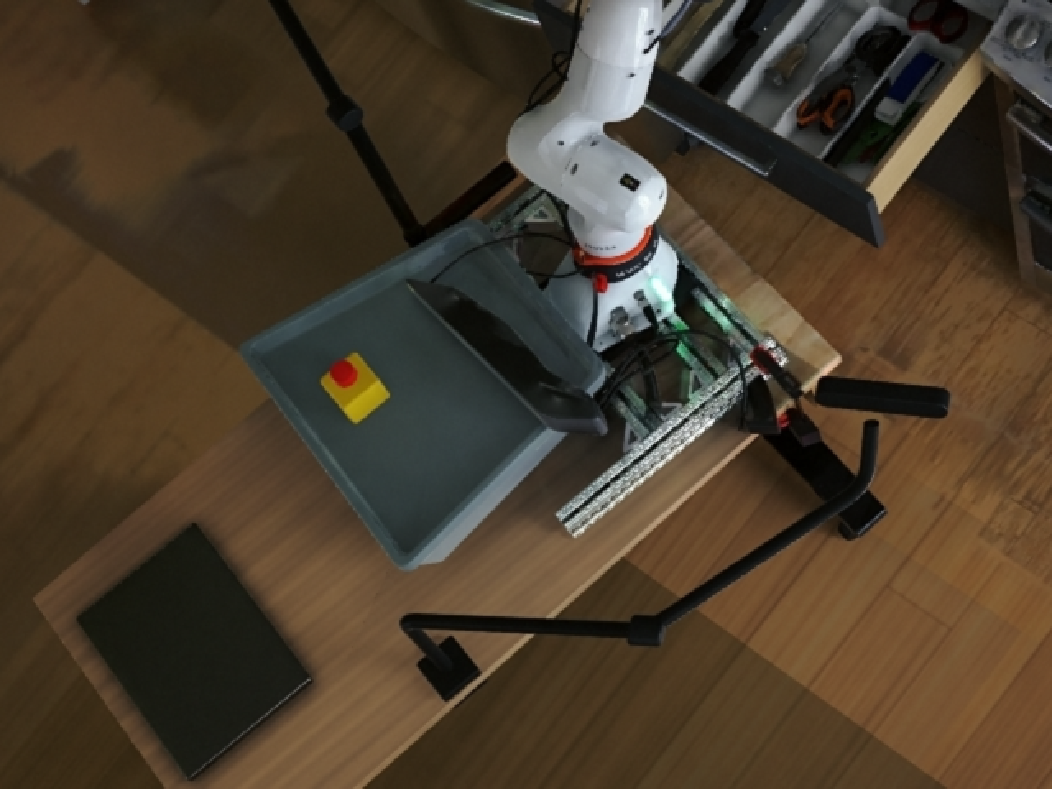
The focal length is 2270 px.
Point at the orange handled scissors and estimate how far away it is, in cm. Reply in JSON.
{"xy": [829, 101], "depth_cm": 354.2}
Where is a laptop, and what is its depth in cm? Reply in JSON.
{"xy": [198, 638], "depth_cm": 347.7}
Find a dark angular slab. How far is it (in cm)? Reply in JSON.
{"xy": [553, 410], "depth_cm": 320.4}
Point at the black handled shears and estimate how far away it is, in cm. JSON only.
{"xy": [890, 51], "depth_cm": 356.7}
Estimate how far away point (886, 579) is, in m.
4.042
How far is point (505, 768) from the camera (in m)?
4.100
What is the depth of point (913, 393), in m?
2.962
